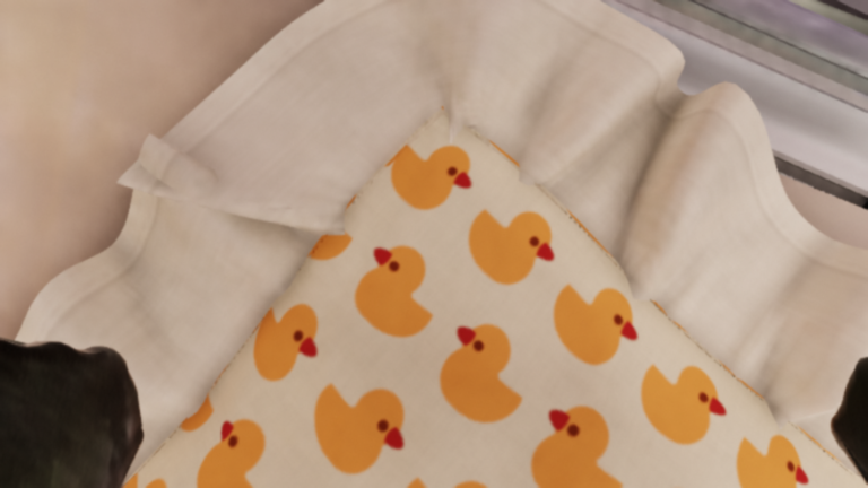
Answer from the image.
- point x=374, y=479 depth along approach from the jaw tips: 2.6 cm
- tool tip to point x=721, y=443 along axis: 3.6 cm
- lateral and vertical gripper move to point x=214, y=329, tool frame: Left 5.1 cm, down 3.5 cm
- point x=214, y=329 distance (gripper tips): 8.3 cm
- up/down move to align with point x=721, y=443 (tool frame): Down 4.8 cm
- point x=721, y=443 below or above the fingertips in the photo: Below
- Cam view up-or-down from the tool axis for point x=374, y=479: Down
